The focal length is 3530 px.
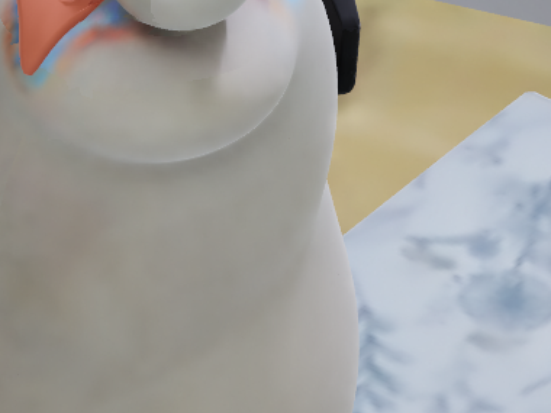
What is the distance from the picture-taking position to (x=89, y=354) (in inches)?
22.00

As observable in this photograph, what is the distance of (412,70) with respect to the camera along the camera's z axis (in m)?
1.68

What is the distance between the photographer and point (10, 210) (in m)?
0.54

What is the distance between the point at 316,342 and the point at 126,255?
0.06 metres

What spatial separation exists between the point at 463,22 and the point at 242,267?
3.792 ft

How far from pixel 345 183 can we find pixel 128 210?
1.06m

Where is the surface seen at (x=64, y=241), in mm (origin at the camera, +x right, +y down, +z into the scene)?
(-32, 5, 541)

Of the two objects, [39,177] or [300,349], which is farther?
[300,349]

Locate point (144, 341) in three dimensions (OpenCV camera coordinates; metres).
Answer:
(-0.021, 0.021, 0.561)

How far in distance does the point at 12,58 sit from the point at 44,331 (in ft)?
0.16

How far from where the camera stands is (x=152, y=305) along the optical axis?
0.56 meters

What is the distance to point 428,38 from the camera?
1.70 meters

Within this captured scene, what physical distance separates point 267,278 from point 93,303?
0.03 metres

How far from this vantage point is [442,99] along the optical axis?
165.7 cm

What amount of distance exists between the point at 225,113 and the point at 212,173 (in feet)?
0.06

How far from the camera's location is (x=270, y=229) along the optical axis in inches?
22.07

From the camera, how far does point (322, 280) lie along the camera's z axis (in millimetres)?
589

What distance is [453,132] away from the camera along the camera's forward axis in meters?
1.64

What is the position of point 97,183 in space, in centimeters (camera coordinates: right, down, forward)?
(-2.7, -0.4, 53.6)
